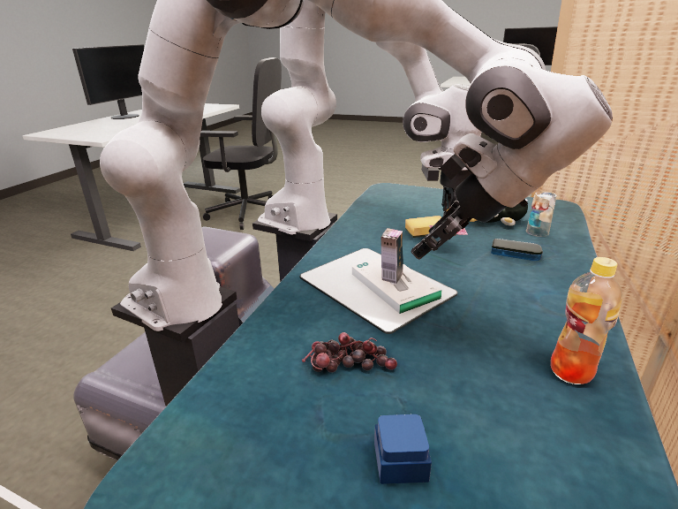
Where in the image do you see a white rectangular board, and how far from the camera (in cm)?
(339, 278), 102.7 cm

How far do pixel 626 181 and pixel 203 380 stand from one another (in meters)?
1.351

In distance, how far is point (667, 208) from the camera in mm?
1338

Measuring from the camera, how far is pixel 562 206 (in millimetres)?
1424

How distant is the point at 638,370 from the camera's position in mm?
1576

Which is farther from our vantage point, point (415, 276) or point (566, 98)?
point (415, 276)

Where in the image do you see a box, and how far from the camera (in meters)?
[391, 254], 0.935 meters

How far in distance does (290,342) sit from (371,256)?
381 mm

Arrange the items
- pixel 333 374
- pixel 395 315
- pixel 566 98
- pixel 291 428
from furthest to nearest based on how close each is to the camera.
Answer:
pixel 395 315, pixel 333 374, pixel 291 428, pixel 566 98

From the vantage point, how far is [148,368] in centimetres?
128.2

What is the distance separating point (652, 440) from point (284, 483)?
519 mm

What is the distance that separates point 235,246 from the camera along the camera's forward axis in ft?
3.729

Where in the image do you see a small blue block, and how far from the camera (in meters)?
[405,450], 0.548 meters

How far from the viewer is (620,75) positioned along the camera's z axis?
1268 millimetres

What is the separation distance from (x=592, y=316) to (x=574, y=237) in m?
0.641

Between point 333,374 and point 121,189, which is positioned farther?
point 333,374

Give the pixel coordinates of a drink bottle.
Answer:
(574, 357)

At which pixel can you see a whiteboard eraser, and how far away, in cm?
(498, 249), 112.4 cm

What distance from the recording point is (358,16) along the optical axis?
1.890 ft

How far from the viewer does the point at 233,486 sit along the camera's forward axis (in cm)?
56.6

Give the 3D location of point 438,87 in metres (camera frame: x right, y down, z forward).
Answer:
(0.242, -0.408, 1.073)

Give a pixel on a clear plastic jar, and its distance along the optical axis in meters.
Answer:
(544,212), 1.192 meters

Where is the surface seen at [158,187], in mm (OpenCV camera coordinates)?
(-295, -109, 694)
